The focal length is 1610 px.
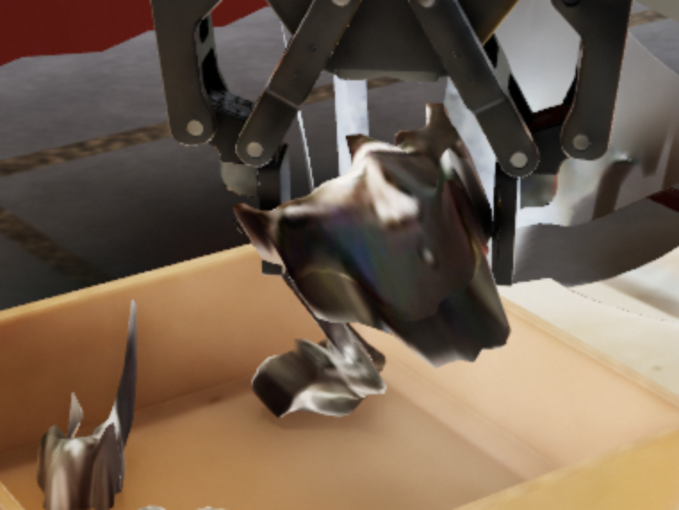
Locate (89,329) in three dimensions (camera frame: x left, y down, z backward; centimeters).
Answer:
(11.0, 3.3, -70.8)

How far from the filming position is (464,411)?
728mm

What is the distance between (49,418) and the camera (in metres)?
0.71

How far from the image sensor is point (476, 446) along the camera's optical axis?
2.295 ft

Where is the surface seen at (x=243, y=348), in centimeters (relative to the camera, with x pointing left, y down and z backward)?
(4.5, 4.4, -75.7)

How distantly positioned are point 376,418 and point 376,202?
0.25 meters

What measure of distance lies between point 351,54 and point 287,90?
0.85 inches

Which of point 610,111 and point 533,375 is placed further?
point 533,375

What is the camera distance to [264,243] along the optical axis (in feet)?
1.61

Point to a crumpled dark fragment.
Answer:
(432,246)

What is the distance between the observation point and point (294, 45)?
467 millimetres

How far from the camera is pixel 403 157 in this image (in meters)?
0.51

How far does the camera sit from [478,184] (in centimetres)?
50.5

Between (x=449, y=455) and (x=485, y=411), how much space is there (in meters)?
0.04

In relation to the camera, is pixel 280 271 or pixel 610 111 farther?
pixel 280 271

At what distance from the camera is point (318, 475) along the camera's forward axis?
0.68 meters

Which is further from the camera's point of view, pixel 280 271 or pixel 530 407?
pixel 530 407

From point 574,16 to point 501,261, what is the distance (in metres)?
0.08
